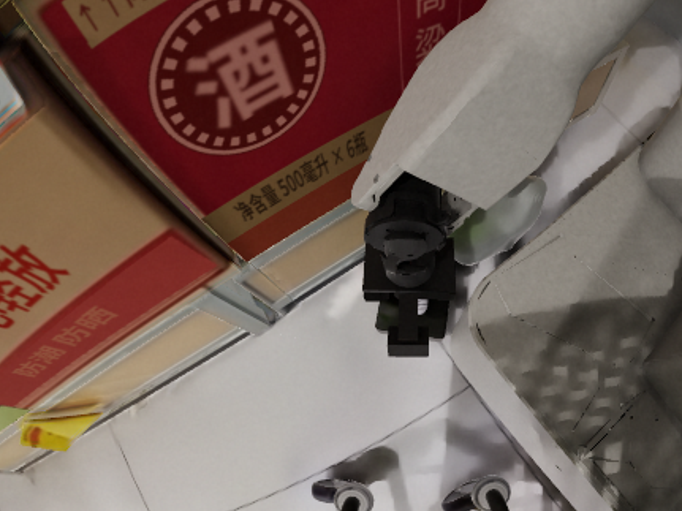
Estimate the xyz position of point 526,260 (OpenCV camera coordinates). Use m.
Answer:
(0.171, 0.006, 0.320)

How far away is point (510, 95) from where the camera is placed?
199 mm

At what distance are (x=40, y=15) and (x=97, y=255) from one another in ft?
0.638

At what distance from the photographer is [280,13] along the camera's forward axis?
0.654ft

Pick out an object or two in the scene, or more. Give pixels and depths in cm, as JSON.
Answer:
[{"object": "display platform", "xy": [168, 348], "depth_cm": 48.8}, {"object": "yellow folded price card", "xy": [45, 434], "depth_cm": 39.6}, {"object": "green carton", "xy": [21, 413], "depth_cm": 39.2}]

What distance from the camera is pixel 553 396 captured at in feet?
0.895

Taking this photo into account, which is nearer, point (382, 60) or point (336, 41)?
point (336, 41)

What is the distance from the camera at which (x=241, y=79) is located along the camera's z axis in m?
0.229

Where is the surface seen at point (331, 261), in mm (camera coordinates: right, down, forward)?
(-14, 9, 541)

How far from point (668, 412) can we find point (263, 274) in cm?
47.1

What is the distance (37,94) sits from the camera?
0.148 meters

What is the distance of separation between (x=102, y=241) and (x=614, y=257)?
462 millimetres

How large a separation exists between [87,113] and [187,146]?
0.080m

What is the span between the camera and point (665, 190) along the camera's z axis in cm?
29.6

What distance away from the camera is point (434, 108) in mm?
224

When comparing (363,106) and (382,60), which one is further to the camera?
(363,106)

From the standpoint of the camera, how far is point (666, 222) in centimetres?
29.9

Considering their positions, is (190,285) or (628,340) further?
(190,285)
